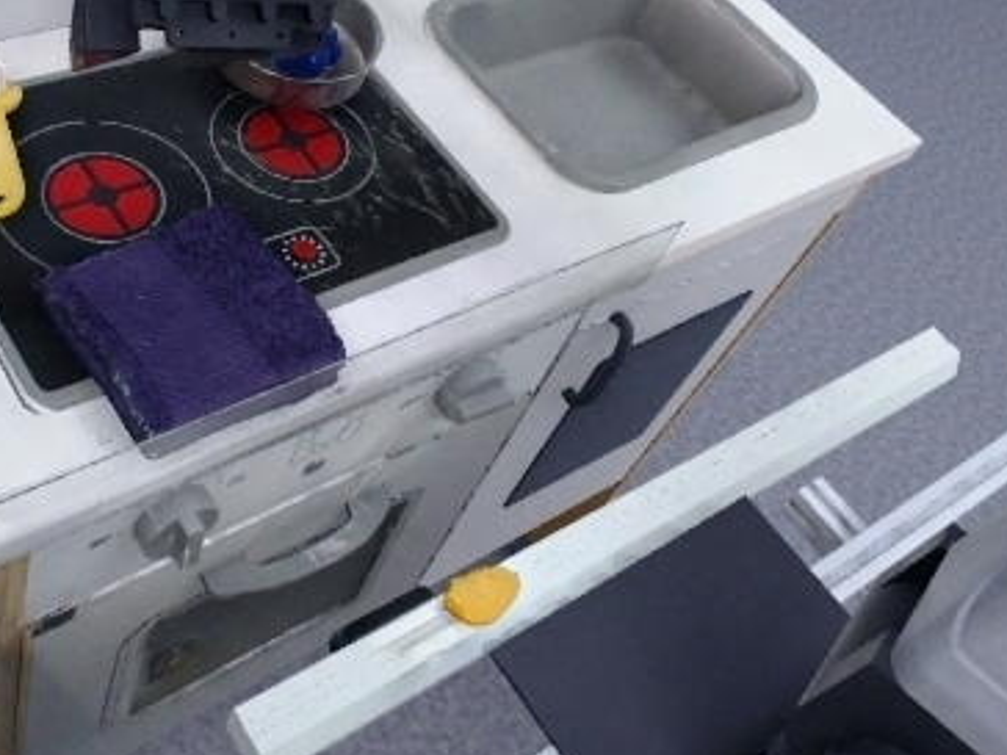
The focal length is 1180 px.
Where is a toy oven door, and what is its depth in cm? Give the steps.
Pixel: (311, 590)
Endpoints: (13, 724), (492, 458)
Size in the image = √((492 − 13)² + (724 − 458)²) = 548 px
Physical size ≈ 33.9 cm
Depth = focal length × physical size ÷ size in the image = 1180 × 33.9 ÷ 548 = 73.0 cm
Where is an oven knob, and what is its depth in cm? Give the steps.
Pixel: (167, 529)
Endpoints: (143, 551), (218, 507)
Size in the image = √((218 − 143)² + (551 − 507)²) = 87 px
Physical size ≈ 4.0 cm
Depth = focal length × physical size ÷ size in the image = 1180 × 4.0 ÷ 87 = 54.3 cm
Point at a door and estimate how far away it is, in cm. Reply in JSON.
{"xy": [582, 427], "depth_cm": 86.9}
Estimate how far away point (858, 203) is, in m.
1.78
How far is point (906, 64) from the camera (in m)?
2.06
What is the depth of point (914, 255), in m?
1.73
